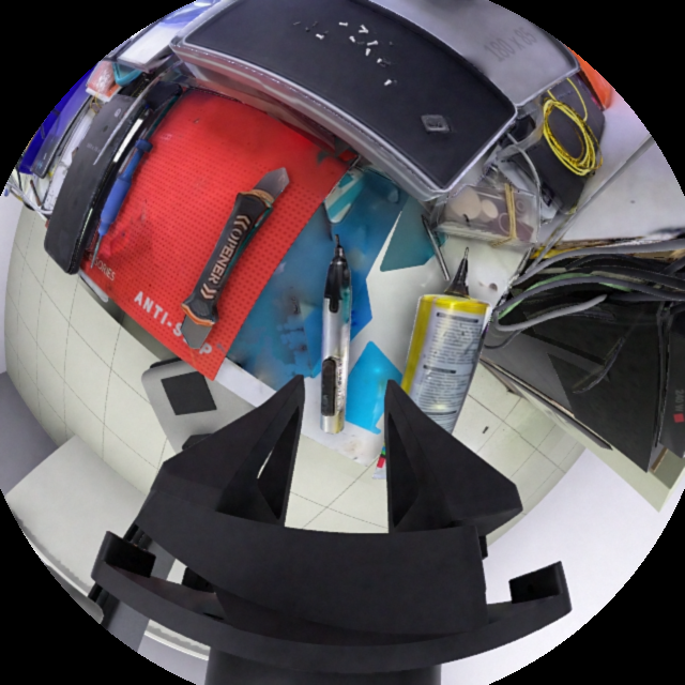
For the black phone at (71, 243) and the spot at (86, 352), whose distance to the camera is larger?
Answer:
the spot at (86, 352)
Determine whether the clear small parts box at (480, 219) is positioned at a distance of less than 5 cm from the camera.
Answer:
no
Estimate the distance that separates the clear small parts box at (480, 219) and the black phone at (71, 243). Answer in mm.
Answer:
around 324 mm
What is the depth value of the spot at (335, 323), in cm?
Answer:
around 15.3 cm
